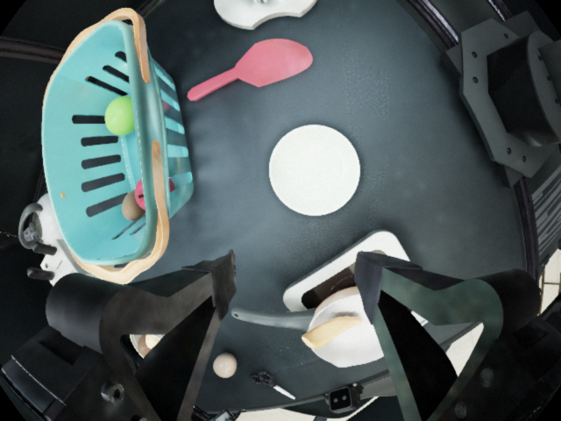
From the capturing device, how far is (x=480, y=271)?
0.240m

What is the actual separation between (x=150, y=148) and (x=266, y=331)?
0.296 metres

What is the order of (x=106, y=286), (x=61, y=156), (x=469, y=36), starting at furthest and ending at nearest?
1. (x=61, y=156)
2. (x=469, y=36)
3. (x=106, y=286)

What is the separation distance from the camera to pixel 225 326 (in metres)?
0.327

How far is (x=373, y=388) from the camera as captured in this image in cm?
42.9

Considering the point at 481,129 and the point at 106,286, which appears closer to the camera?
the point at 106,286

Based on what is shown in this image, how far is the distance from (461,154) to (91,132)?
1.599ft

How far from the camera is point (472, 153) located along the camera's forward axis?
0.209 m

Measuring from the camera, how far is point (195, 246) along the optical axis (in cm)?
29.7

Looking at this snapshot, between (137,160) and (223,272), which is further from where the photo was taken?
(137,160)

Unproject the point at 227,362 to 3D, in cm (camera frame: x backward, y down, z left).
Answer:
(-31.3, 25.3, 8.8)

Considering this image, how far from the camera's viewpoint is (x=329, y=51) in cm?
21.2

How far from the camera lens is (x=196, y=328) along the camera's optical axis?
67 millimetres

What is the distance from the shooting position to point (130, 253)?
0.168m

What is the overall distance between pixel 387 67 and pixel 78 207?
413 millimetres

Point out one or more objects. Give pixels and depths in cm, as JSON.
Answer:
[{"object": "teal basket", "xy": [147, 162], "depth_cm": 14.4}, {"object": "white plate", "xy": [330, 170], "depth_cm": 24.4}, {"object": "pinkish red flat utensil", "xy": [278, 64], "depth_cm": 22.3}]

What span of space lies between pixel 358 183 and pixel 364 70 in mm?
132

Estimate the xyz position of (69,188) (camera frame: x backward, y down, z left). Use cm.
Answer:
(-19.9, -2.8, 26.7)
